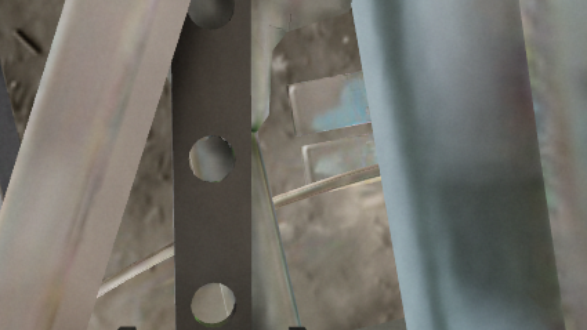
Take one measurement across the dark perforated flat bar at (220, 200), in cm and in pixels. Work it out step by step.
Real span ≈ 1.9 cm
Opposite edges: (172, 201), (251, 200)
Span in pixels = √((251 - 172)² + (201 - 200)²) = 79 px
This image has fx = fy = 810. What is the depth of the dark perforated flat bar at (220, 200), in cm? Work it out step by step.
Depth = focal length · real span / span in pixels = 810 · 1.9 / 79 = 19.5 cm
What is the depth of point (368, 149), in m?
0.84
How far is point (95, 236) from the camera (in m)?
0.18
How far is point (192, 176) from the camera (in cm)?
19.5
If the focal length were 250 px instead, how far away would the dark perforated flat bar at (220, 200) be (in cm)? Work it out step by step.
Depth = focal length · real span / span in pixels = 250 · 1.9 / 79 = 6.0 cm
